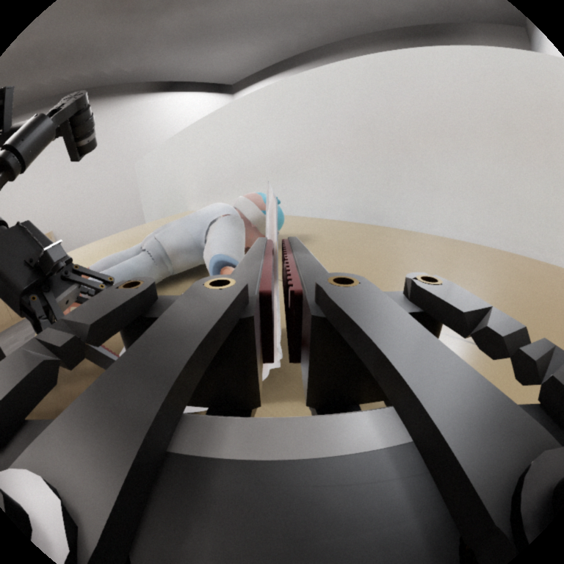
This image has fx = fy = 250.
**Question:** Next: the spot at <107, 270> or the spot at <402, 437>, which is closer to the camera?
**Answer:** the spot at <402, 437>

**Question:** Depth of the spot at <194, 249> from the viewer in centimeters? A rough figure will do.
**Answer:** approximately 42 cm

**Question:** Give me the depth of the spot at <371, 369>. Measure in centimeters. A rough figure will do.
**Answer:** approximately 3 cm

**Question:** Check which of the spot at <444, 371> and the spot at <275, 320> is farther from the camera.
**Answer:** the spot at <275, 320>

**Question:** How much distance separates the camera from the spot at <78, 104> in centimeters? A rough figure will do.
**Answer:** approximately 29 cm

